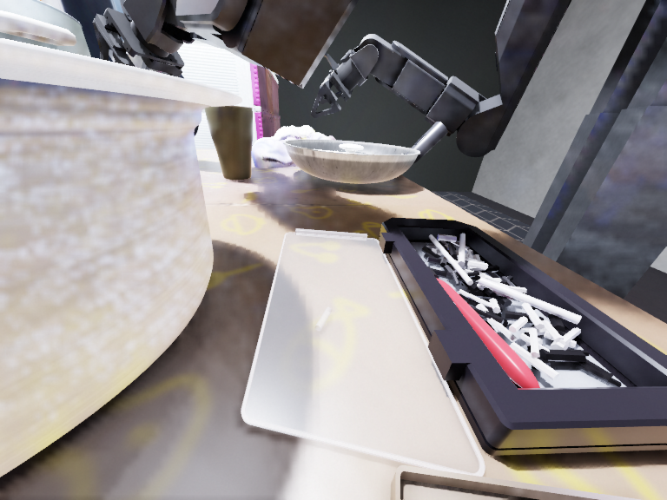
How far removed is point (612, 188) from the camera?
9.73 inches

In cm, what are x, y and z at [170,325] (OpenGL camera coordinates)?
(-7.0, -3.3, -10.2)

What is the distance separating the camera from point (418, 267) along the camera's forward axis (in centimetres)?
16.5

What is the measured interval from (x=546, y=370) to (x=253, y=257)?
0.197 meters

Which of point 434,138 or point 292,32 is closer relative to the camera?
point 292,32

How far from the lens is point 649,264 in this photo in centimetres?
25.8

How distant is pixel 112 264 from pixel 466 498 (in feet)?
0.438

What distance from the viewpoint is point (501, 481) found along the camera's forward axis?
0.246 feet

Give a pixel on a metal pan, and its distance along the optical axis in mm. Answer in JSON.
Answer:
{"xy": [382, 157], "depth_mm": 387}

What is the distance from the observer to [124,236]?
7.5cm

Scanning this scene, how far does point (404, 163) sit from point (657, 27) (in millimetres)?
289

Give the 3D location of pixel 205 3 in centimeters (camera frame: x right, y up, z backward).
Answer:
(-10.8, 20.8, -20.0)

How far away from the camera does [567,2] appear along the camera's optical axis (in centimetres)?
39.0

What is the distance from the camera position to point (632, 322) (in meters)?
0.160

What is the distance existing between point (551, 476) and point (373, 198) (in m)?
0.349

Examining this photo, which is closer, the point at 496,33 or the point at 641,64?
the point at 641,64

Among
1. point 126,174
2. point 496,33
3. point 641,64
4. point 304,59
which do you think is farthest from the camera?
point 496,33

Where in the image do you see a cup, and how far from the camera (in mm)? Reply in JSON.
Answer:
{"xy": [238, 120], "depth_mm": 383}

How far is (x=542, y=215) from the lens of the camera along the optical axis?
0.372m
